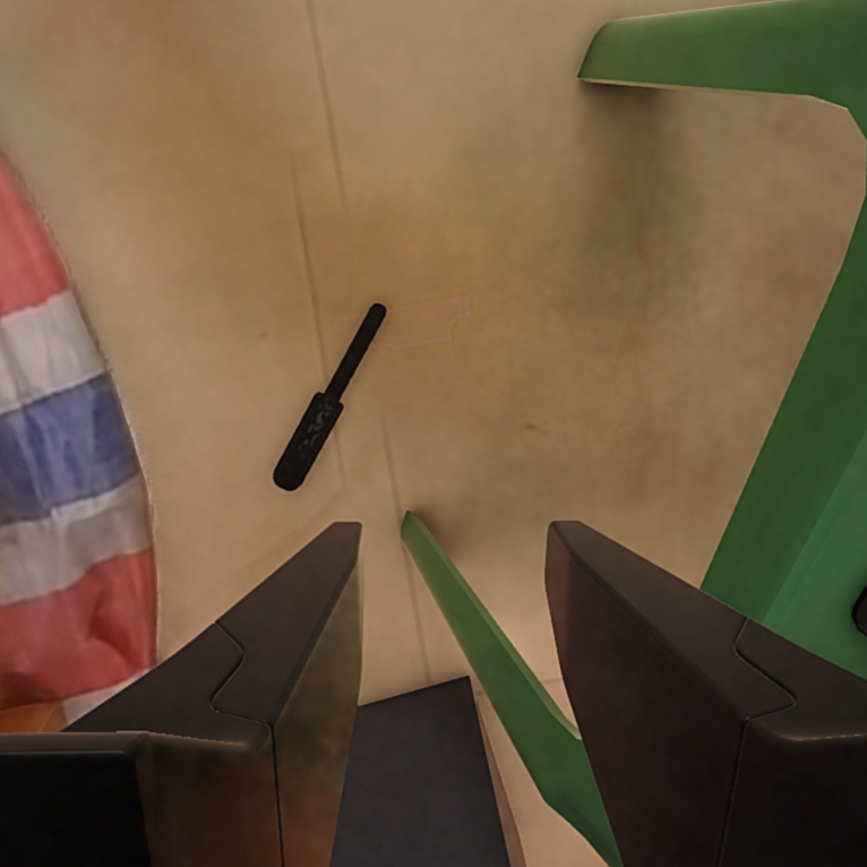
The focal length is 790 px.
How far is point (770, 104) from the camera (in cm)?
43.4
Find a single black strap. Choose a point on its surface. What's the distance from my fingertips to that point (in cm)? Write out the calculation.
Where the fingertips would meet: at (454, 556), depth ~ 11.1 cm
Single black strap: at (311, 445), depth ~ 47.3 cm
Forward = object depth - fingertip depth = 47.3 - 11.1 = 36.2 cm
Right of the fingertips ~ -6.1 cm
Down from the fingertips ~ -0.5 cm
Straight-line distance = sqrt(forward**2 + right**2 + down**2) = sqrt(36.2**2 + (-6.1)**2 + (-0.5)**2) = 36.7 cm
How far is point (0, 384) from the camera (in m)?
0.441
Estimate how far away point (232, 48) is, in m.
0.413
